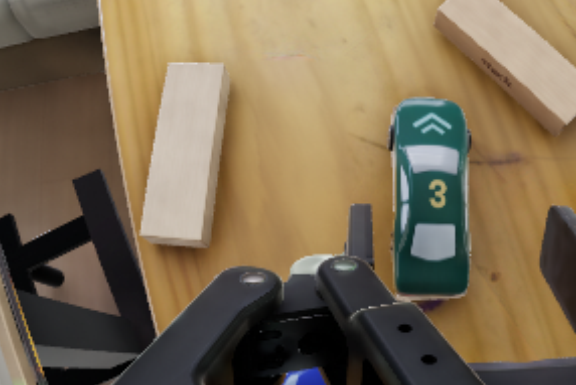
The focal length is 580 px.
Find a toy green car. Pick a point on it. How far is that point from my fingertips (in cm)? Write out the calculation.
Where the fingertips would meet: pixel (459, 230), depth ≈ 16.7 cm
Toy green car: pixel (438, 166), depth ≈ 19.8 cm
Ahead = object depth - fingertip depth = 19.8 - 16.7 = 3.1 cm
Right of the fingertips ≈ -0.1 cm
Down from the fingertips ≈ -1.8 cm
Distance = √(ahead² + right² + down²) = √(3.1² + (-0.1)² + (-1.8)²) = 3.6 cm
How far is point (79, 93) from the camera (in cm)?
137.0
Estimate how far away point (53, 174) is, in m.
1.294
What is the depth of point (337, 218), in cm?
23.0
